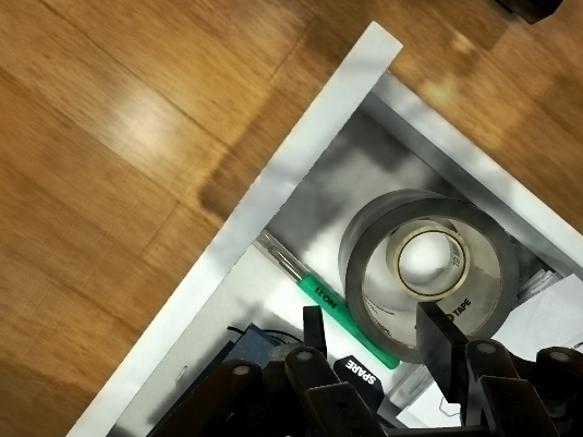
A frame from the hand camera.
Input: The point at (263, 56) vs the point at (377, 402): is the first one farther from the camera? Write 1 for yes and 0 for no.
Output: 1
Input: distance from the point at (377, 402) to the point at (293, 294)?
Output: 103 millimeters
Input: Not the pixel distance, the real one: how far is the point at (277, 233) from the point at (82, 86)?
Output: 642 millimeters
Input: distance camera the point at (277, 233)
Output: 270 millimeters
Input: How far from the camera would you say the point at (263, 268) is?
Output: 274 millimeters
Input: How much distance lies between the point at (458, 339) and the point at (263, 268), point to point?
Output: 164 millimeters
